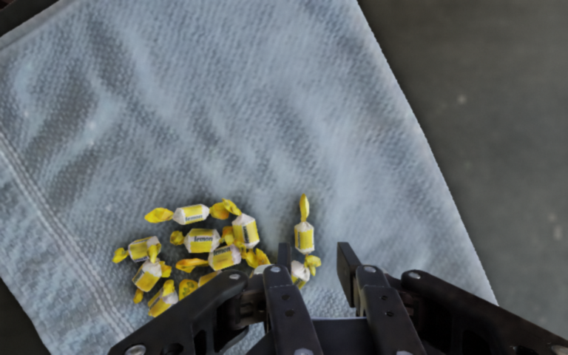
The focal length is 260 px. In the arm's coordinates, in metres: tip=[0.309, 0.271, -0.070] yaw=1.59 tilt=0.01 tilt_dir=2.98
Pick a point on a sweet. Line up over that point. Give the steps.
Sweet: pixel (302, 240)
Spot straight below the gripper: (309, 244)
Error right in the picture ≈ -0.006 m
Error up in the picture ≈ 0.003 m
Picture right, in the arm's axes = (cos(yaw), sin(yaw)) = (cos(1.59), sin(1.59)) = (-0.019, 1.000)
Picture up, in the arm's axes = (-sin(yaw), cos(yaw)) = (-1.000, -0.019)
Move = error right × picture right + error up × picture up = -0.006 × (-0.019, 1.000) + 0.003 × (-1.000, -0.019) = (-0.003, -0.006) m
Goal = tip + move = (0.309, 0.271) + (-0.003, -0.006) = (0.306, 0.265) m
Distance to move = √((-0.003)² + (-0.006)²) = 0.007 m
Lined up before the move (within 0.02 m)? 0.007 < 0.02, so yes
